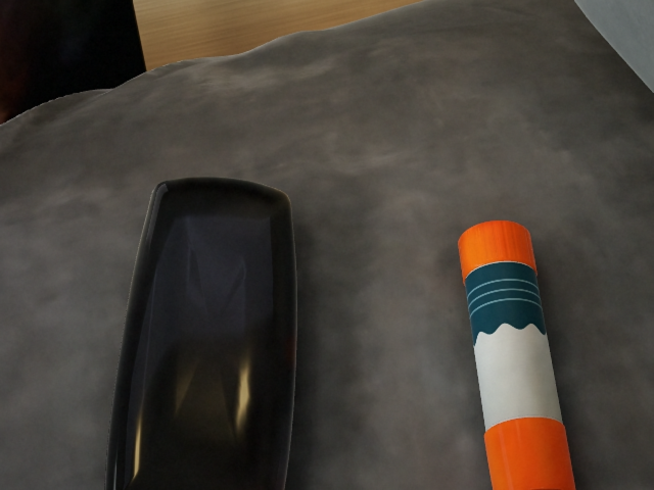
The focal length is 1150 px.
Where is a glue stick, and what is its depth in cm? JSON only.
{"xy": [498, 264], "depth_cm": 41.5}
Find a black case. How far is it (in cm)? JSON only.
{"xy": [179, 324], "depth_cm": 41.1}
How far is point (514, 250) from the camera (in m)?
0.42
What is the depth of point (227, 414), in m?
0.39
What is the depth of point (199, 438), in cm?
38.8
